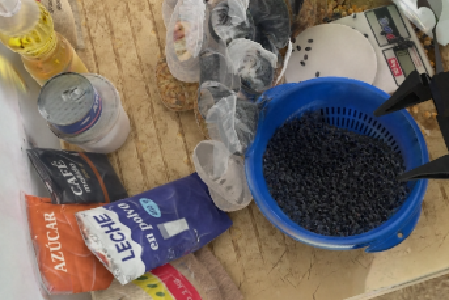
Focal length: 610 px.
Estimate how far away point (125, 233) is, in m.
0.87
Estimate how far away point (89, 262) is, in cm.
85.3
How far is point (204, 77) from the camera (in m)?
0.91
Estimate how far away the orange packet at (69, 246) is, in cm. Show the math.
Real span: about 12.9 cm
Edges: (66, 204), (73, 293)
Apparent span = sqrt((73 - 66)^2 + (293 - 204)^2) = 89 px
Depth = focal length * real span / apparent span = 610 * 12.9 / 89 = 88.4 cm
